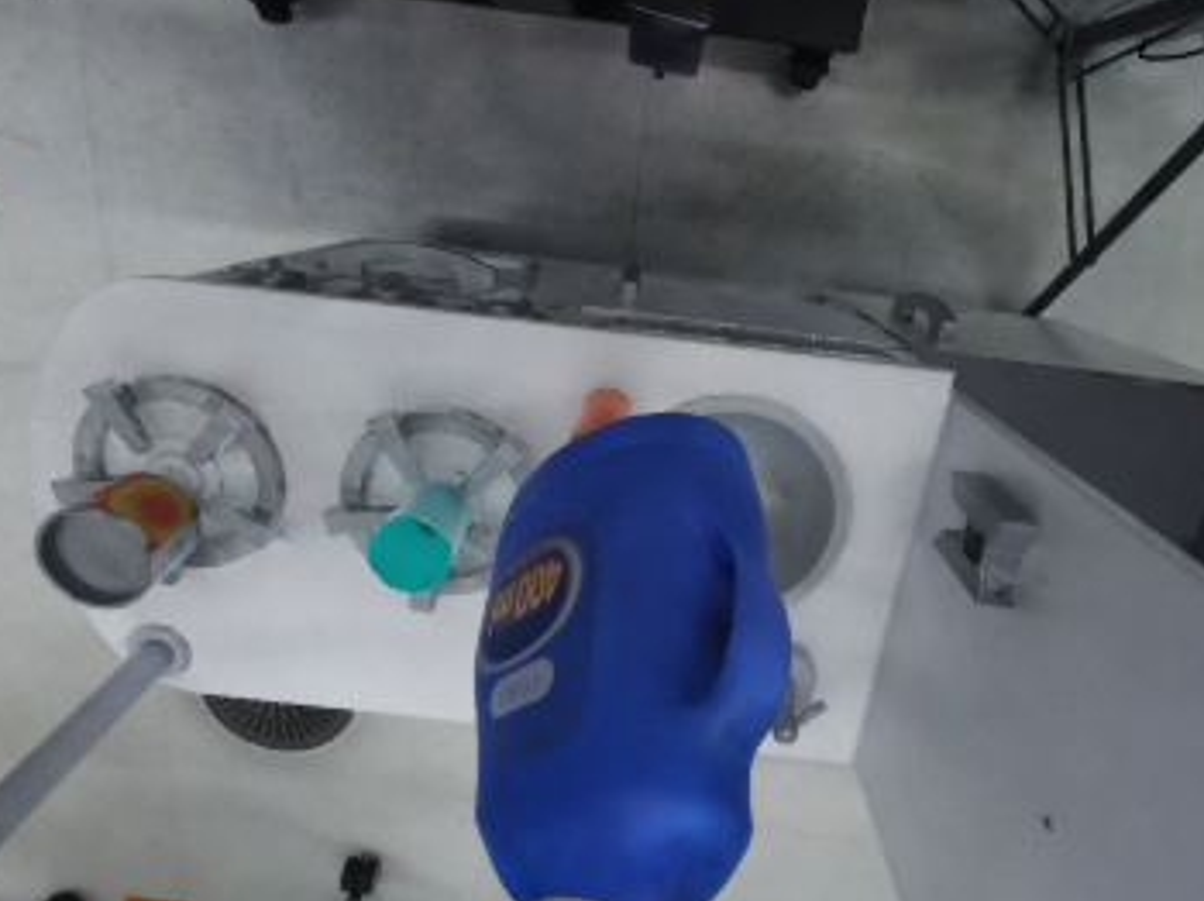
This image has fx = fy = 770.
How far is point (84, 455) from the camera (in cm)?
49.1
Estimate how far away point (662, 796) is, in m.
0.124
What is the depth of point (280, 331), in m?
0.472
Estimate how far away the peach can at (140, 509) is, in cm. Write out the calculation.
True size ~ 6.0 cm
Endpoints: (113, 480), (185, 558)
Apparent size = sqrt((185 - 113)**2 + (558 - 480)**2) = 106 px
Depth = focal length * true size / apparent size = 770 * 6.0 / 106 = 43.6 cm
